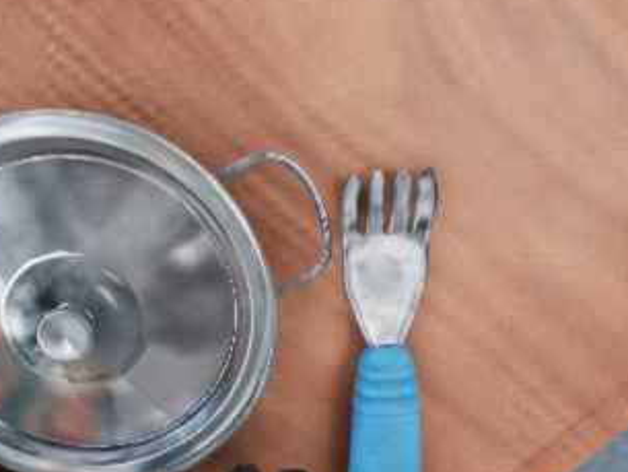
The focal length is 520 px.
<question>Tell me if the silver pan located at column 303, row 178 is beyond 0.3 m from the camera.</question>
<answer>No.</answer>
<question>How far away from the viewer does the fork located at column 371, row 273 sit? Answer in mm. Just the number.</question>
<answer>162</answer>
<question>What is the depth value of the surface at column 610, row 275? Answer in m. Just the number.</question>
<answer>0.177</answer>
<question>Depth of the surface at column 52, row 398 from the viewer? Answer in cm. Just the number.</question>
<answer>12.5</answer>
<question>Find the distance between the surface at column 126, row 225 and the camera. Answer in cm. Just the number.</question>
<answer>11.9</answer>
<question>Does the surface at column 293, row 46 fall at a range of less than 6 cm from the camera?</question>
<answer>No.</answer>
